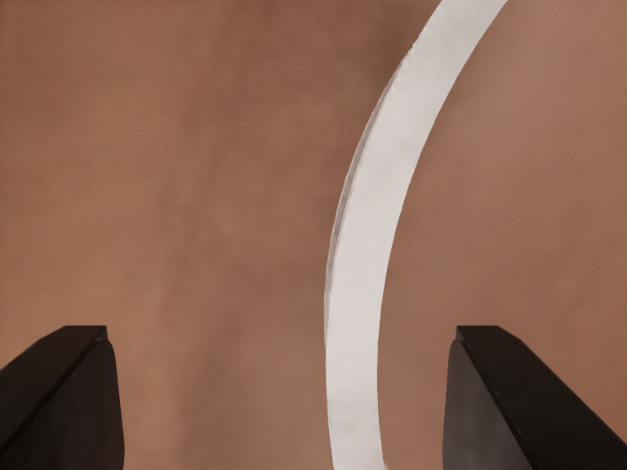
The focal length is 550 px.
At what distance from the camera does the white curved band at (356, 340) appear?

Approximately 2.7 inches.

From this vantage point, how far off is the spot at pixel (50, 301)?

Estimated at 9.0 inches.

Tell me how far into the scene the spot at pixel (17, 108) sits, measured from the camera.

Somewhere near 8.8 inches.

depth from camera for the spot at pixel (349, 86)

The camera is 8.8 inches from the spot at pixel (349, 86).

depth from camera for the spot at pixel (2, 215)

Looks like 9.0 inches.

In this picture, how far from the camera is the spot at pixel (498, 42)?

Close to 8.7 inches.

